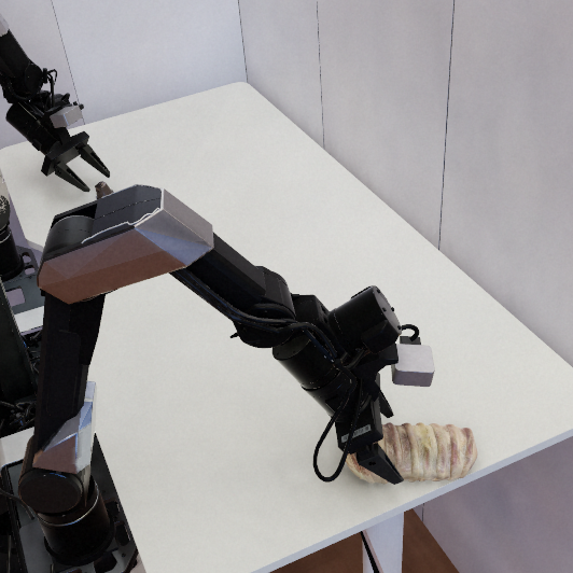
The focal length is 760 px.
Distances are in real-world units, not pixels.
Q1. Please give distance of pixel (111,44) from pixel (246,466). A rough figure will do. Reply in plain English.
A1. The Euclidean distance from pixel (111,44) to pixel (246,466) measures 109 cm.

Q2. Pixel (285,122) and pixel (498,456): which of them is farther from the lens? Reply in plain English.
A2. Ranking pixel (285,122) and pixel (498,456) by depth, the farther comes out as pixel (285,122).

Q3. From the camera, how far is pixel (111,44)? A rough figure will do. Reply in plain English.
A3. Pixel (111,44) appears at a camera distance of 164 cm.

